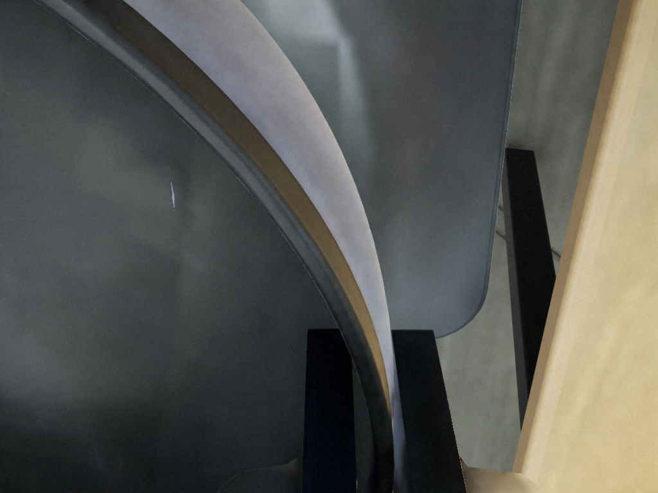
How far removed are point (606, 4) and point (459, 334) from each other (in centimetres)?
55.3

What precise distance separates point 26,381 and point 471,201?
129 mm

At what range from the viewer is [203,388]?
0.610ft

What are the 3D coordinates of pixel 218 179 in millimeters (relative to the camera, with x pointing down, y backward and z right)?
(-15, -159, -25)

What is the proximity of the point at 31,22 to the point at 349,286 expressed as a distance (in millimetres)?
100

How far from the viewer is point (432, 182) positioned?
168 mm

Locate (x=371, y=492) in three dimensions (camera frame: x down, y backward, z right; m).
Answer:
(0.036, -0.105, 0.006)

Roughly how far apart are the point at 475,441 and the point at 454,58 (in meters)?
1.245

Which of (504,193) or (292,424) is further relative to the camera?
(504,193)

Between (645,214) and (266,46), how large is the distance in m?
0.144

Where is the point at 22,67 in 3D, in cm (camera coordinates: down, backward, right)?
(-3.8, -15.2, -6.6)

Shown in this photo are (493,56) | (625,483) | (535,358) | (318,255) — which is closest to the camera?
(318,255)

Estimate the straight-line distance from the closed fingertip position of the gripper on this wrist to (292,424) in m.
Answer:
0.051

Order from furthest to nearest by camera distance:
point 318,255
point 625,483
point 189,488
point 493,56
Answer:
1. point 625,483
2. point 189,488
3. point 493,56
4. point 318,255

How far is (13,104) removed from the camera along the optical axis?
15.8cm

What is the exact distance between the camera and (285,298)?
0.166 metres

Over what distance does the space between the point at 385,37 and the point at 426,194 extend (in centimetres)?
3.9

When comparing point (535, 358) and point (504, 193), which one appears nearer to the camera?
point (535, 358)

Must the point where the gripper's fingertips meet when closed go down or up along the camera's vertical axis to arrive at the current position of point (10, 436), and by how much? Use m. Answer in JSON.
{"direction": "down", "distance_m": 0.031}

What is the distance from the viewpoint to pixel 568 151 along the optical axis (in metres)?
0.972

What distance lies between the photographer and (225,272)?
0.567 feet

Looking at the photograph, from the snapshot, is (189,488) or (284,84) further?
(189,488)

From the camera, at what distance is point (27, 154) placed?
165 millimetres

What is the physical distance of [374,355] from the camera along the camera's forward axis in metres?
0.087

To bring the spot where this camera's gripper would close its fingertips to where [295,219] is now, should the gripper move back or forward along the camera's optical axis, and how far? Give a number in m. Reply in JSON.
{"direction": "back", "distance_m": 0.045}

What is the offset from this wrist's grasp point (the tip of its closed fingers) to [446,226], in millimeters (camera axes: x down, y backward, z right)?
(-26, -54, 22)

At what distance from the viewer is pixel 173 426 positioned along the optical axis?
0.621ft
